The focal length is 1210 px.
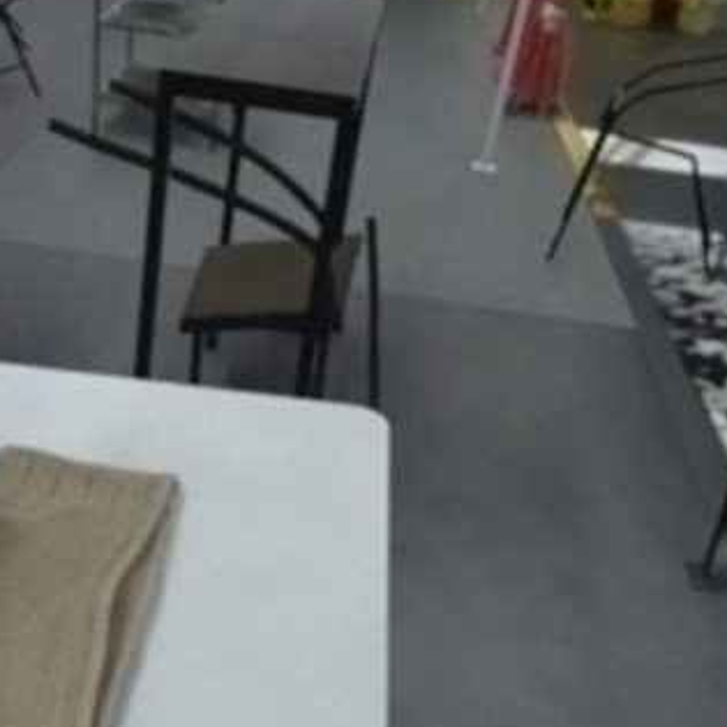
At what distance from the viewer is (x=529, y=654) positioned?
7.286 feet

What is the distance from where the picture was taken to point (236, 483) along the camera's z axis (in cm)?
109.5

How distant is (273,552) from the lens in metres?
1.003

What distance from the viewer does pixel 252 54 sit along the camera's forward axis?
7.195 feet

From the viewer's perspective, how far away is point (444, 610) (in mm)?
2311

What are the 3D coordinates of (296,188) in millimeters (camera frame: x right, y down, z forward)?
(-150, -389, 2762)

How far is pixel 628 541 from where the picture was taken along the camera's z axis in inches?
103.82

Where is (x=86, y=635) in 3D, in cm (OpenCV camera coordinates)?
(-19.8, 19.4, 84.7)

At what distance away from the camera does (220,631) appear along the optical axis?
35.43 inches

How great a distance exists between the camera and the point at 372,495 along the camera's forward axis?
1.106 meters

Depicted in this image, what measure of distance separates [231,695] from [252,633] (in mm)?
73

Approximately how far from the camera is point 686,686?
2195 millimetres

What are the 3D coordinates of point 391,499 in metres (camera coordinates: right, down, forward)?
(0.061, 0.302, 2.662)
